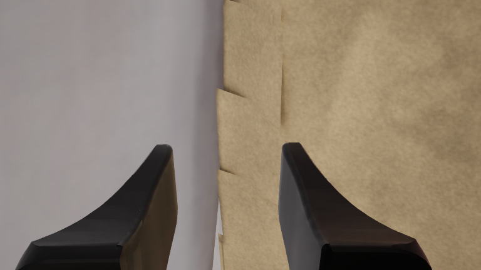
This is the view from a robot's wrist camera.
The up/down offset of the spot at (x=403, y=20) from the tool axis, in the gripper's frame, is 15 millimeters down.
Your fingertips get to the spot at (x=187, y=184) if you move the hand 51 millimeters to the left, 247 millimeters down and 336 millimeters forward.
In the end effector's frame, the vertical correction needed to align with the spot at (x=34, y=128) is 93 millimeters down.
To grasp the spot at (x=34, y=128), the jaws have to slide left.
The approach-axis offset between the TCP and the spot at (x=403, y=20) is 182 millimeters.
